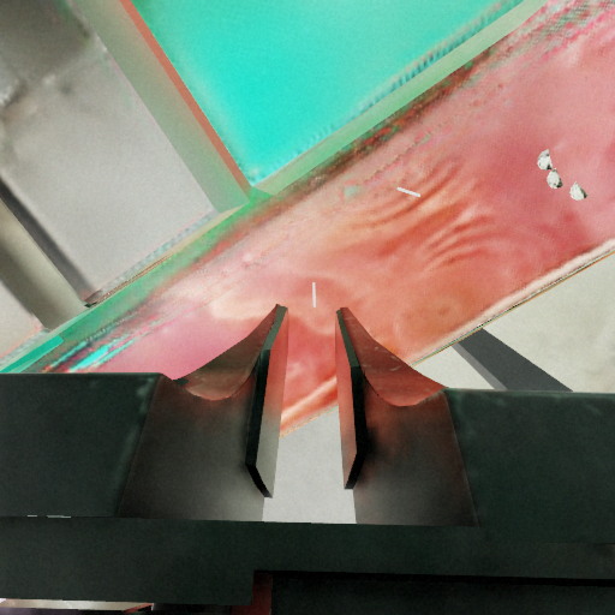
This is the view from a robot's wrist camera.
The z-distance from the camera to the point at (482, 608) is 26 millimetres.
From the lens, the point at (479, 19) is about 83 millimetres away.
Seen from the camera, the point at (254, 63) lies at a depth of 83 millimetres.
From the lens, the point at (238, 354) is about 95 millimetres away.
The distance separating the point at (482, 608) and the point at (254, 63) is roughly 99 millimetres.
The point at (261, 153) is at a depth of 86 millimetres.
